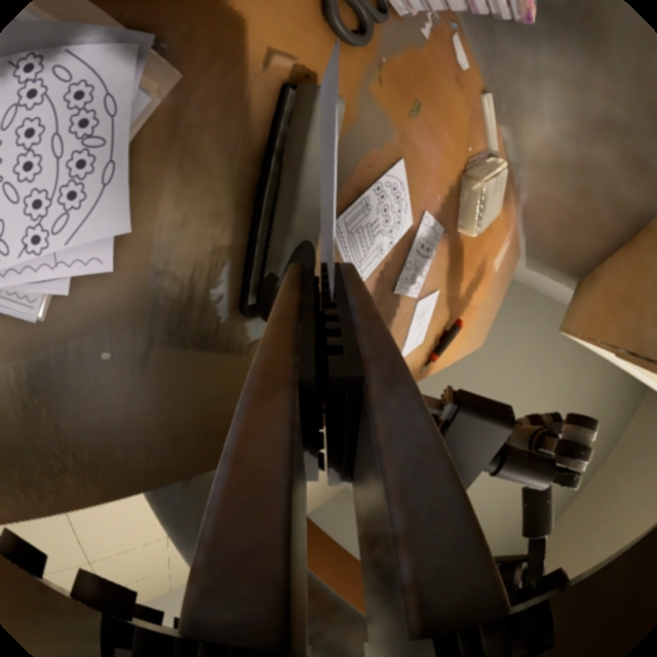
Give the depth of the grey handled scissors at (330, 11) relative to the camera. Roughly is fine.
The depth is 13 centimeters.

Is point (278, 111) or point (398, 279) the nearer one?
Should be point (278, 111).

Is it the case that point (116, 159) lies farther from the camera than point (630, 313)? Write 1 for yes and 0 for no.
0

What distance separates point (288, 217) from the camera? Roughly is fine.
About 17 centimeters.

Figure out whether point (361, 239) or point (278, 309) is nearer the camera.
That would be point (278, 309).

